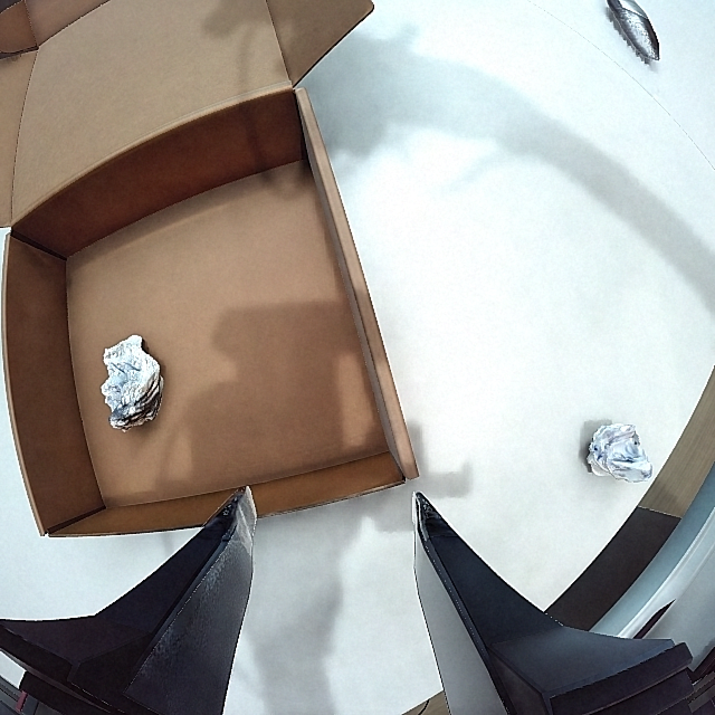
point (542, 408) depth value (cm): 18.9
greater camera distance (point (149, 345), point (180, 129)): point (149, 345)
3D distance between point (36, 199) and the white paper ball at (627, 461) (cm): 37.8
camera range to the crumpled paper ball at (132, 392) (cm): 16.6
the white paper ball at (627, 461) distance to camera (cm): 15.8
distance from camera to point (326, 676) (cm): 17.9
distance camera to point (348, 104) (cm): 20.2
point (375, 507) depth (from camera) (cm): 18.7
